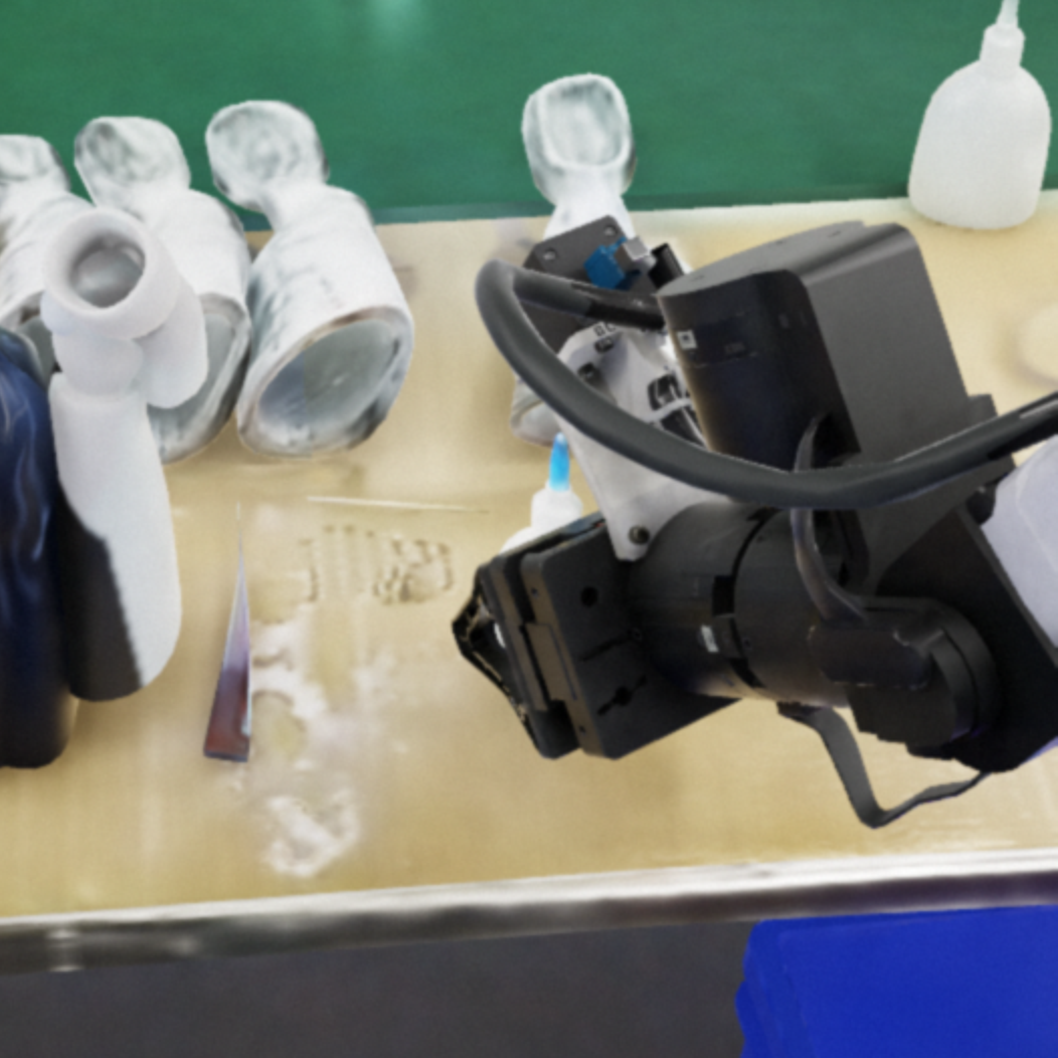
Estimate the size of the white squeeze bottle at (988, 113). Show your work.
Real size ≈ 8.3 cm
Edges: (966, 226), (1006, 24)
Apparent size = √((1006 − 966)² + (226 − 24)²) = 206 px
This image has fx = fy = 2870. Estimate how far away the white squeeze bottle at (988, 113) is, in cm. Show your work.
Distance from the camera = focal length × real size / apparent size = 2870 × 8.3 / 206 = 115.6 cm
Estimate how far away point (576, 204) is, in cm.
108.6
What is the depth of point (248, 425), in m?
1.01
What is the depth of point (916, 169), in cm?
112.2
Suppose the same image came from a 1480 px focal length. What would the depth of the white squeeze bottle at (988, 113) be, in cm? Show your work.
Distance from the camera = focal length × real size / apparent size = 1480 × 8.3 / 206 = 59.6 cm
